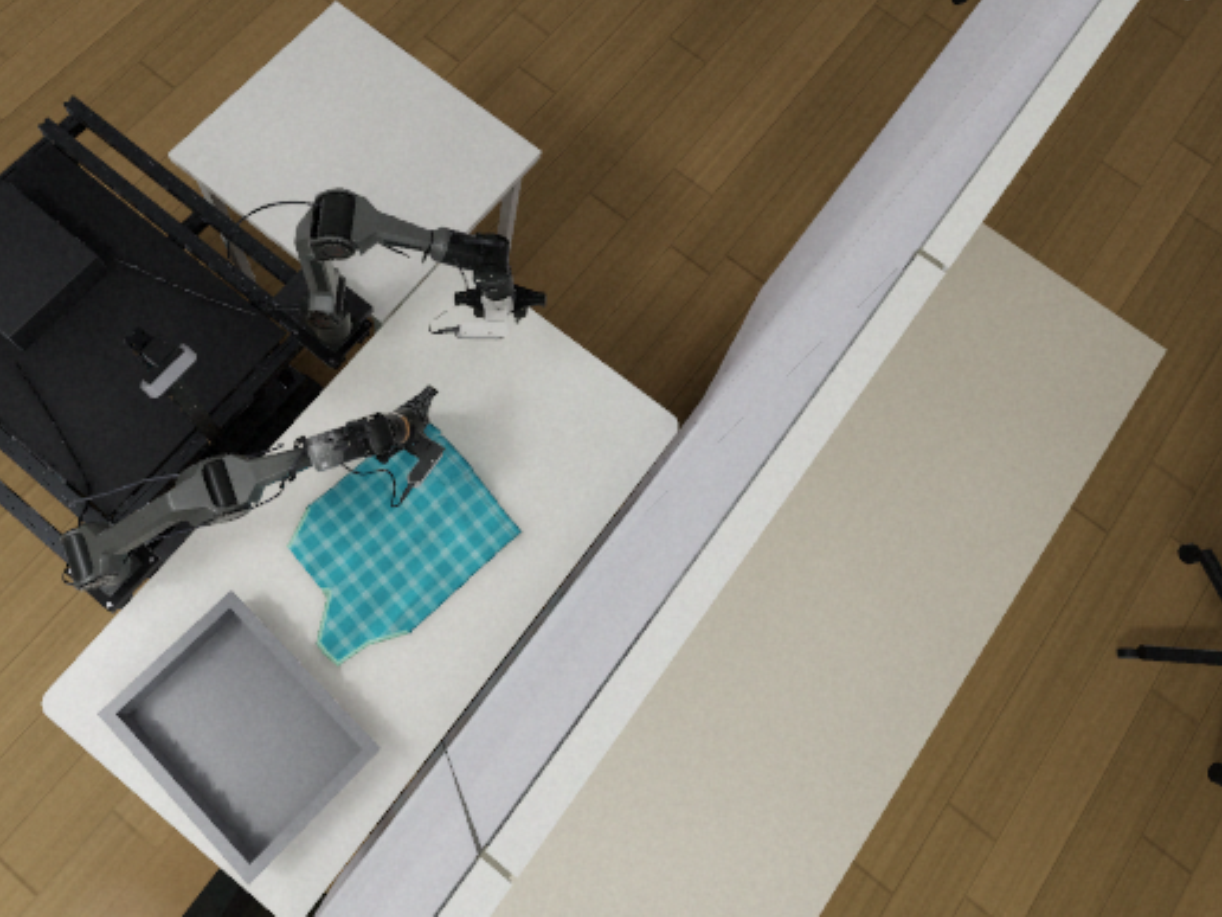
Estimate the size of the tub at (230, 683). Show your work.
Real span ≈ 38.0 cm
Opposite edges: (161, 654), (314, 816)
Span in the image = √((314 - 161)² + (816 - 654)²) = 223 px
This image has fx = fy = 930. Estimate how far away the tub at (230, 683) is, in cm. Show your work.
Distance from the camera = focal length · real span / span in the image = 930 · 38.0 / 223 = 158.5 cm
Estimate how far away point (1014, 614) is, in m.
2.568
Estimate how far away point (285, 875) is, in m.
1.584
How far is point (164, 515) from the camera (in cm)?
141.4
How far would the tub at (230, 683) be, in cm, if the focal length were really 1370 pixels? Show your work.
Distance from the camera = focal length · real span / span in the image = 1370 · 38.0 / 223 = 233.5 cm
